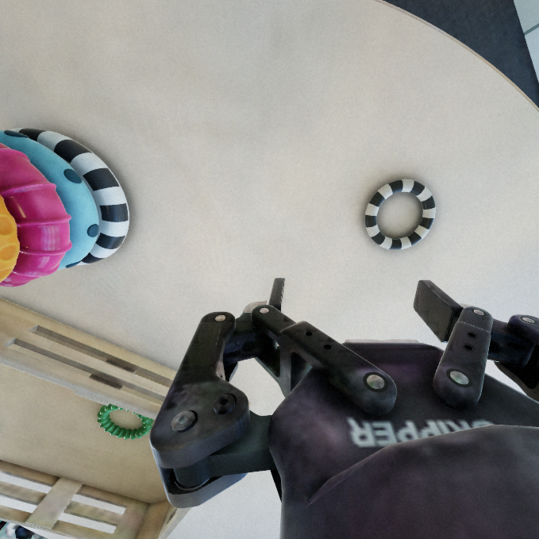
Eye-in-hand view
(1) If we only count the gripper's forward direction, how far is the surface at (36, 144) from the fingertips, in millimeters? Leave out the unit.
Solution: 27
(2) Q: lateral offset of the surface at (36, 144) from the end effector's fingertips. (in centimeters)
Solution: 20.5 to the left
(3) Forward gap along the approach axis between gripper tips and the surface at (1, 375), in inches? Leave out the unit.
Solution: 2.6
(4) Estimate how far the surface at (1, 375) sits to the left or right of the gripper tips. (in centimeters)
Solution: 37.7 to the left
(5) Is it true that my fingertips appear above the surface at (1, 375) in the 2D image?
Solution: yes
